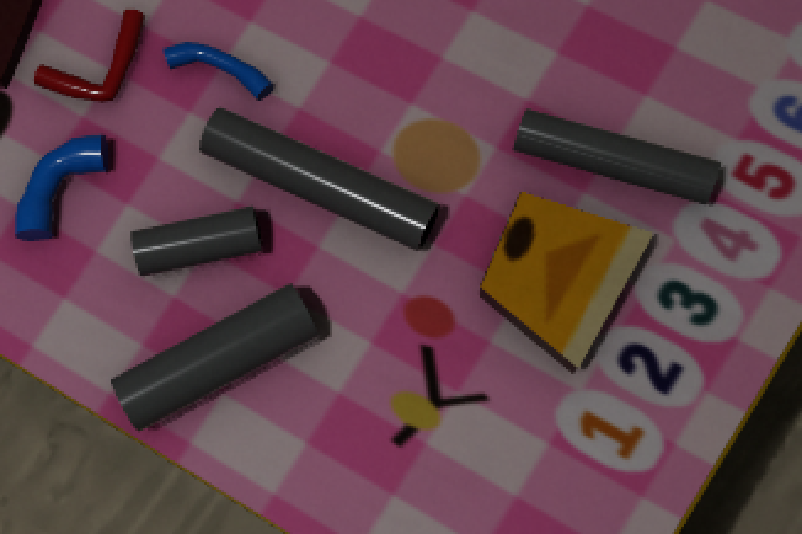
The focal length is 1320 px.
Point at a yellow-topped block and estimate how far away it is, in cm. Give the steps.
Pixel: (544, 264)
Endpoints: (521, 330), (587, 211)
Size in pixels = sqrt((587 - 521)^2 + (330 - 211)^2) = 136 px
True size: about 6.7 cm
Depth = focal length * true size / size in pixels = 1320 * 6.7 / 136 = 65.0 cm
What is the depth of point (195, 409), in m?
0.668
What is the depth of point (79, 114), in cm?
71.4
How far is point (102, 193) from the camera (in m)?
0.702
